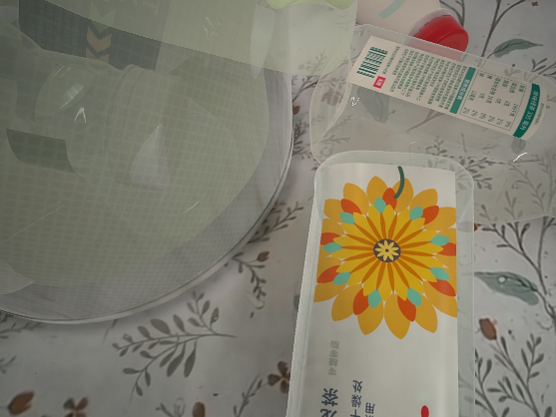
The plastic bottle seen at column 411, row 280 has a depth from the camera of 6.2 inches.
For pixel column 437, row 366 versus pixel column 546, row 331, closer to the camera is pixel column 437, row 366.
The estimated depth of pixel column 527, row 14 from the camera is 11.5 inches.
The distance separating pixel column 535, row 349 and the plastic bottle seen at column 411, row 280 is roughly 3.5 inches.
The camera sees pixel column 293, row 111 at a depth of 10.9 inches.
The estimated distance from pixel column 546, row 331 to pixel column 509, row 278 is 1.0 inches.
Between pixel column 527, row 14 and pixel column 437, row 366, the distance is 9.6 inches.
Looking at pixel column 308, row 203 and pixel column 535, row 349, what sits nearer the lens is pixel column 535, row 349.
